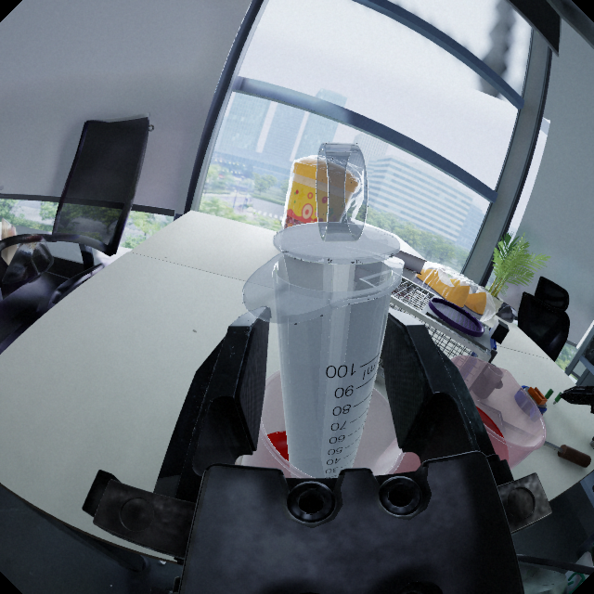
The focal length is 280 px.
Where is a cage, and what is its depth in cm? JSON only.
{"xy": [484, 348], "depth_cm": 24.9}
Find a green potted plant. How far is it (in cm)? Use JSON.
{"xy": [506, 273], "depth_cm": 70.7}
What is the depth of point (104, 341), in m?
0.231
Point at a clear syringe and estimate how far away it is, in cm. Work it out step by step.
Position in the image: (322, 402)
Endpoints: (243, 286), (386, 323)
Span in the image = sqrt((386 - 243)^2 + (323 - 286)^2) = 148 px
Real span: about 4.3 cm
Depth = focal length * real span / span in the image = 280 * 4.3 / 148 = 8.1 cm
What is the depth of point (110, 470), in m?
0.132
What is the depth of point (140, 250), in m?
0.435
